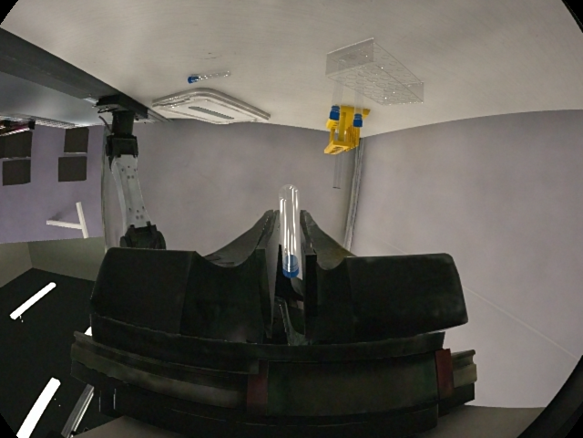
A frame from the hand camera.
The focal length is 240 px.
side offset from the fingertips to the clear well plate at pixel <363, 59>: 7.7 centimetres right
side offset from the fingertips to the clear tube at pixel <338, 179>: 10.5 centimetres right
the clear well plate distance along gripper axis: 17.8 centimetres
